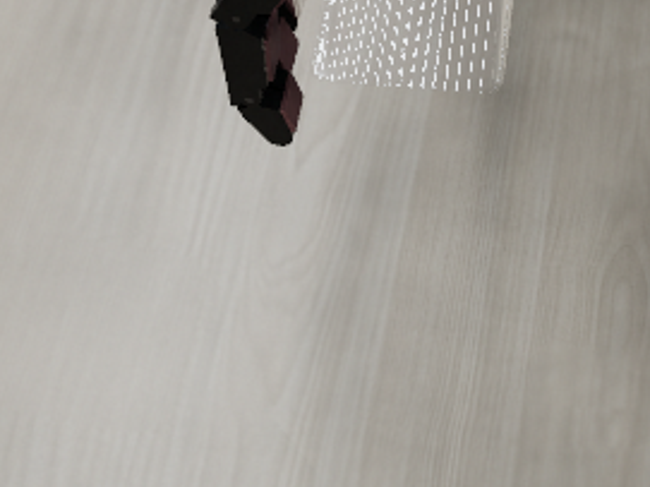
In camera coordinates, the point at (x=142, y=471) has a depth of 922 millimetres.
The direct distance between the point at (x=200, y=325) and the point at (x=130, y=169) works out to 116 millimetres.
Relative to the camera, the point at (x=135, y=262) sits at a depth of 995 millimetres.
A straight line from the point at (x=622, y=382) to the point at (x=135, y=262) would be 280 millimetres long.
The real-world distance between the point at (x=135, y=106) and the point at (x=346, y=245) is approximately 163 millimetres.
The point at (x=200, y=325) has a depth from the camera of 971 millimetres.
